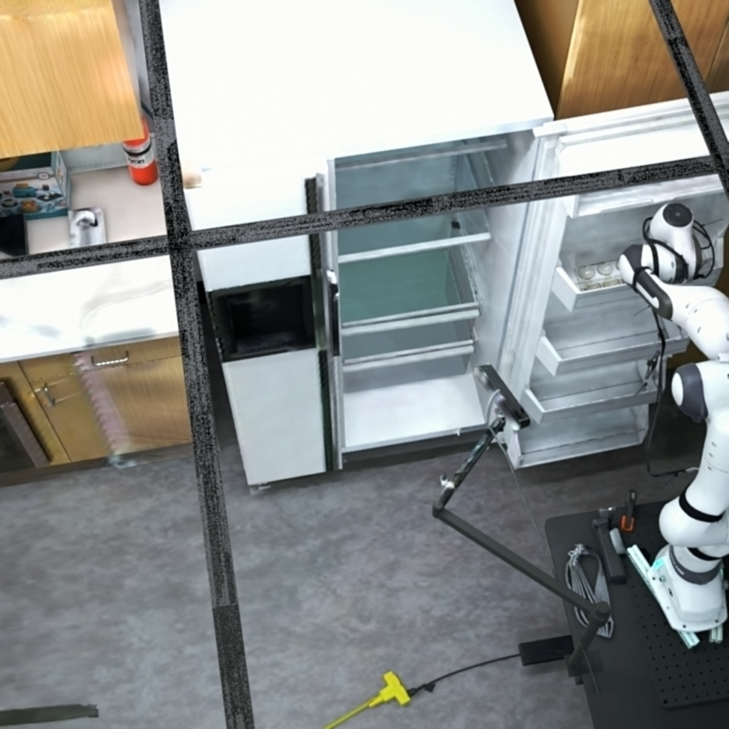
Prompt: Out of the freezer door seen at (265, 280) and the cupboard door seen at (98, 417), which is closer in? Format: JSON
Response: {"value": "freezer door"}

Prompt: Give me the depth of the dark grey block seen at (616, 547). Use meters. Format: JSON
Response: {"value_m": 2.95}

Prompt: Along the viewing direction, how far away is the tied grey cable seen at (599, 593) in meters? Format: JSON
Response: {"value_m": 2.93}

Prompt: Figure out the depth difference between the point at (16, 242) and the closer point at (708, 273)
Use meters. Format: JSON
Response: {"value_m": 0.59}

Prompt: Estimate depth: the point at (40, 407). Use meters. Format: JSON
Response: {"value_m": 3.67}

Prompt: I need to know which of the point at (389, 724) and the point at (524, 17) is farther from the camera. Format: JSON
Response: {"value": "point at (389, 724)"}

